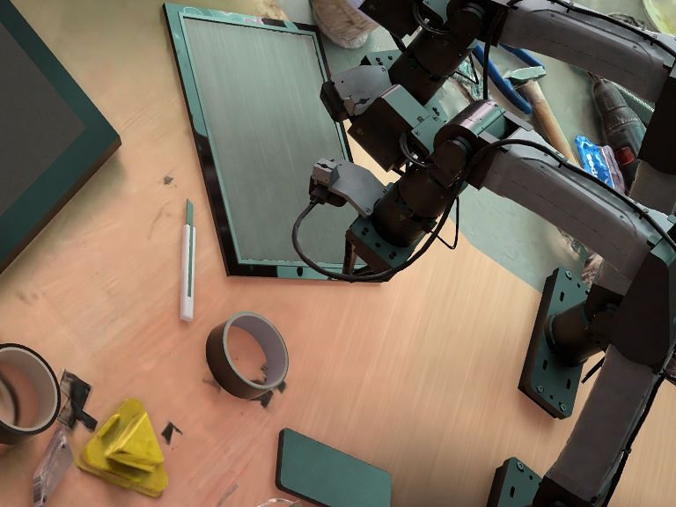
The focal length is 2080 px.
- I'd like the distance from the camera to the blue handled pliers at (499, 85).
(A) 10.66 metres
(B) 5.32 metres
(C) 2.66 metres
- C
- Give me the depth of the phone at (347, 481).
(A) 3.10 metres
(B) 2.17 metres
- B
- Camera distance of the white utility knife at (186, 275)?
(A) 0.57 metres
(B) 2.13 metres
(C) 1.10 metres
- B
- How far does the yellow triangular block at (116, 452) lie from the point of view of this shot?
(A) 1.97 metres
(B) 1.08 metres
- A
